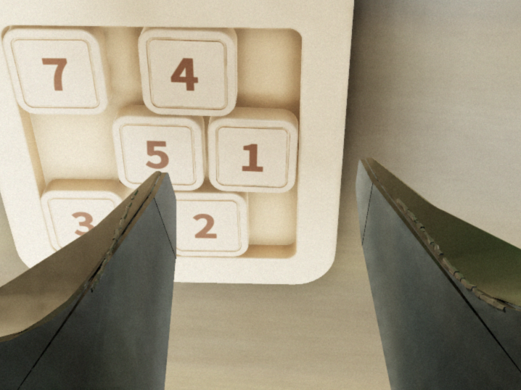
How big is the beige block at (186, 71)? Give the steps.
Physical span ≈ 2.8 cm
Opposite edges: (140, 71), (237, 71)
Span in pixels = 237 - 140 = 97 px
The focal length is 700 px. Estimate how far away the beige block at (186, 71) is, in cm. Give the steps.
Depth = focal length × physical span / span in pixels = 700 × 2.8 / 97 = 20.2 cm
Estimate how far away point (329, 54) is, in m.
0.200
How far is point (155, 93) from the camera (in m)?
0.208
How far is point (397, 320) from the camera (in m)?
0.118
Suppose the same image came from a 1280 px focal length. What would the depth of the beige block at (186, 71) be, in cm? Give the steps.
Depth = focal length × physical span / span in pixels = 1280 × 2.8 / 97 = 36.9 cm
